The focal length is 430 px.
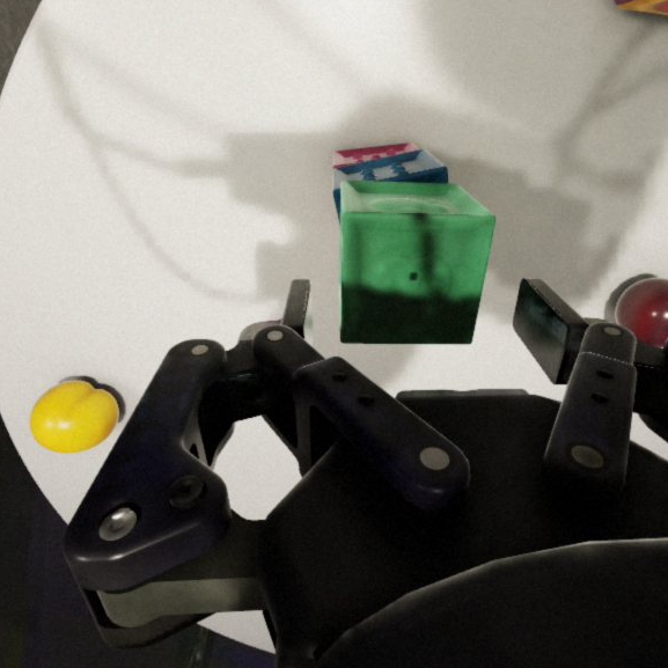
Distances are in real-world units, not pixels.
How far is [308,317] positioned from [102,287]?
0.27 metres

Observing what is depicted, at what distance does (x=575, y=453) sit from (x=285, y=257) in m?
0.28

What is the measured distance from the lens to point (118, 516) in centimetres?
6.9

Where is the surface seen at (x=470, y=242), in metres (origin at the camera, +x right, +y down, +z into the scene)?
(0.050, -0.034, 0.154)

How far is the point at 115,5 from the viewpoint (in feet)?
0.80

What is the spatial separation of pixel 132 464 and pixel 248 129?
0.837 feet

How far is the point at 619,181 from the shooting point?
294 millimetres

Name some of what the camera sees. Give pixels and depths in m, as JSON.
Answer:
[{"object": "blue building block", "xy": [430, 167], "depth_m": 0.202}, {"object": "yellow fruit", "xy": [80, 405], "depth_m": 0.355}, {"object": "green building block", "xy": [405, 266], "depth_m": 0.158}]

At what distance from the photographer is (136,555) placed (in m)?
0.07

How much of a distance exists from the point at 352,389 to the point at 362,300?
0.272 feet

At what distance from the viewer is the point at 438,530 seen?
0.07 metres

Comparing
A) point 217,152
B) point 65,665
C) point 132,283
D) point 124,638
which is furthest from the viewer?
point 65,665

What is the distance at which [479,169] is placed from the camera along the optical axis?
290 mm

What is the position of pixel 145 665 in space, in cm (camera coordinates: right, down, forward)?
(-31.5, 55.2, 77.6)

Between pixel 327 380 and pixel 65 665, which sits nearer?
pixel 327 380

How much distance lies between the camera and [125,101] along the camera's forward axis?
0.27 meters

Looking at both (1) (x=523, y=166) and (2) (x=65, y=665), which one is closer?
(1) (x=523, y=166)

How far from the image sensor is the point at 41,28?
24.9 centimetres
